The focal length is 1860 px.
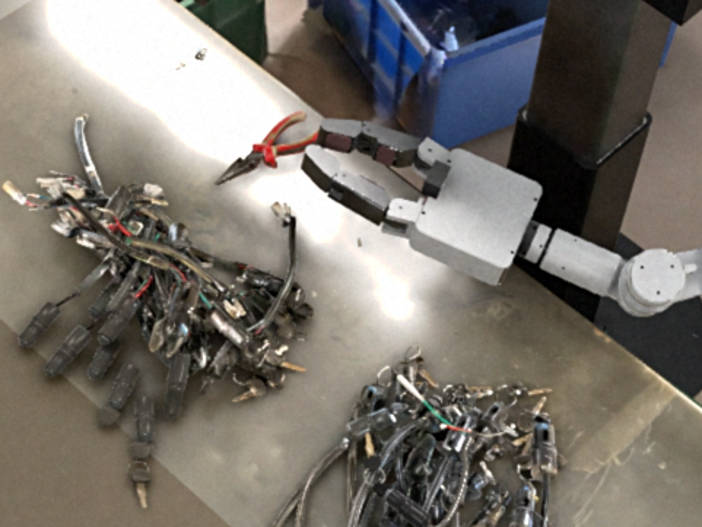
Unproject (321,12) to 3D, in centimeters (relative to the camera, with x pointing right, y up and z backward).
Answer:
(-5.8, 49.8, -371.2)

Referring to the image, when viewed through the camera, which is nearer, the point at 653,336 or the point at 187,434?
the point at 187,434

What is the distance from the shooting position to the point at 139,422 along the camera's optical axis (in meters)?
2.190

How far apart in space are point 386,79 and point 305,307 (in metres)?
1.285

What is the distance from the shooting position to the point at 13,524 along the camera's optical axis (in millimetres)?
2125

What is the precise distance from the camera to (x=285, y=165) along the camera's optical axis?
2.458m

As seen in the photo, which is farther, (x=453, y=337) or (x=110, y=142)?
(x=110, y=142)

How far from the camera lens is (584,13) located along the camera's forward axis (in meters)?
2.318

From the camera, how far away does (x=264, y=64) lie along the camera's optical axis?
3.620m

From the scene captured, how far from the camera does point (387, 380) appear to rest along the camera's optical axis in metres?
2.270

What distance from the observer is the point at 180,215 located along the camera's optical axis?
2.399 meters

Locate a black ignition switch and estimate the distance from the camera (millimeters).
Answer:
(180, 314), 2190 millimeters

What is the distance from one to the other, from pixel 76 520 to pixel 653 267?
2.399 ft

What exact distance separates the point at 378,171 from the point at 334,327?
0.258m

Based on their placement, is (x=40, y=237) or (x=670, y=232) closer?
(x=40, y=237)

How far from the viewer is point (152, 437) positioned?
2189 millimetres

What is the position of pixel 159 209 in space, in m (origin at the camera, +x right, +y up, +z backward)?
(-0.242, 0.068, -2.368)

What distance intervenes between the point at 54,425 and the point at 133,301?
0.177 m
